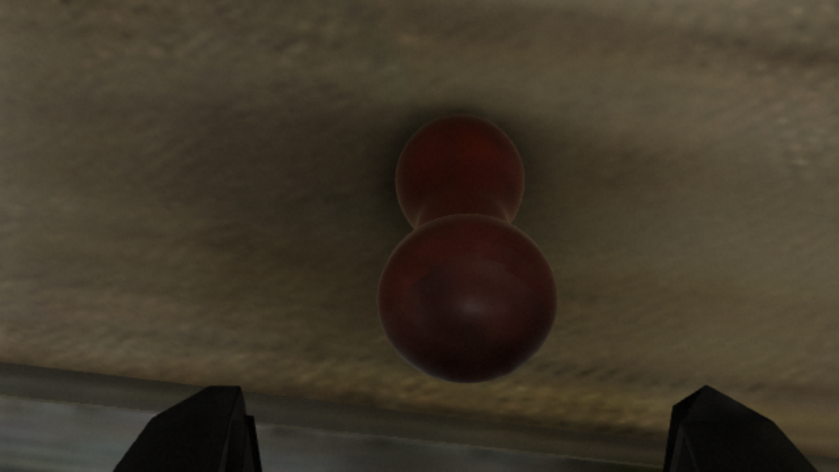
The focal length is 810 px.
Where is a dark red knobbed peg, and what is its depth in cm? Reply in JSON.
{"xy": [467, 169], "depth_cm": 14.4}
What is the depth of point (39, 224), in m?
0.17
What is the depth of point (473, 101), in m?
0.16
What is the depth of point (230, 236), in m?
0.18
